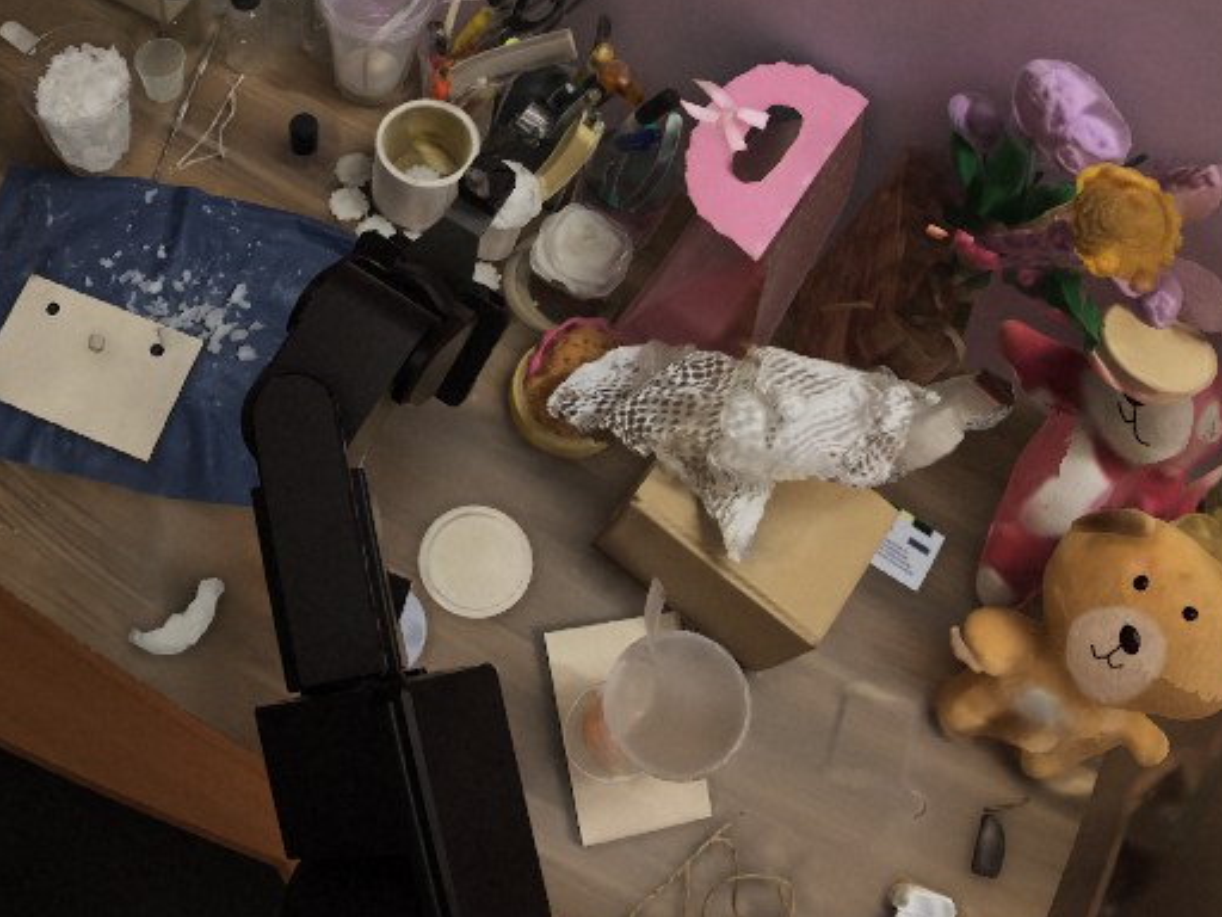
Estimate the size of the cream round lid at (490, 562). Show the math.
Real size ≈ 8.0 cm
Edge pixels: (418, 562), (532, 562)
Size in the image = 532 − 418 = 114 px
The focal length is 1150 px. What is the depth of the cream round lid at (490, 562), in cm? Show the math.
Distance = focal length × real size ÷ size in the image = 1150 × 8.0 ÷ 114 = 80.7 cm
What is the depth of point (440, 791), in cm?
48.7
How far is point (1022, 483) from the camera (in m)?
0.814
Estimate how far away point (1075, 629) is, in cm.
73.0
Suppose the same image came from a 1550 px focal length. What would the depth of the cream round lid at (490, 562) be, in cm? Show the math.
Distance = focal length × real size ÷ size in the image = 1550 × 8.0 ÷ 114 = 108.8 cm
